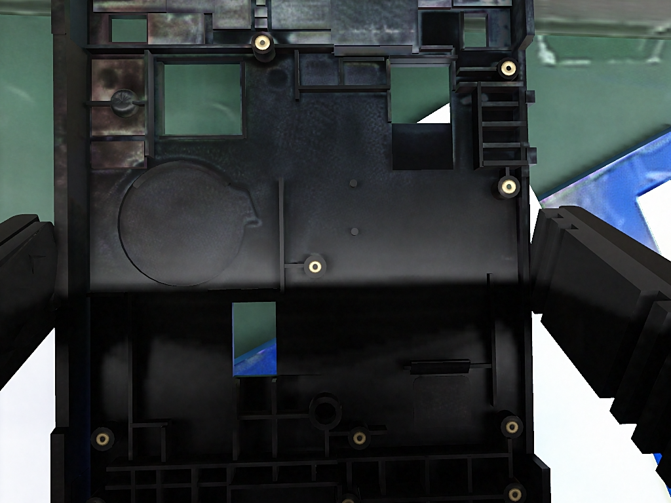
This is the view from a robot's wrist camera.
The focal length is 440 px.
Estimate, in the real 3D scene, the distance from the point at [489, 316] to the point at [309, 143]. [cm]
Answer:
4.1 centimeters.
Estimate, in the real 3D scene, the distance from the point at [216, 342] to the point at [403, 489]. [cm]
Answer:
3.8 centimeters.
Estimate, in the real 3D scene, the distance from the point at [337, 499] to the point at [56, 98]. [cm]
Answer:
7.5 centimeters.
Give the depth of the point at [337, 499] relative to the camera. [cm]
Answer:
6.7 centimeters.
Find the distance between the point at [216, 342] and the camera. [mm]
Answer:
71 millimeters.
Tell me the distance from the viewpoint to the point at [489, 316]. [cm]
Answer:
7.2 centimeters.
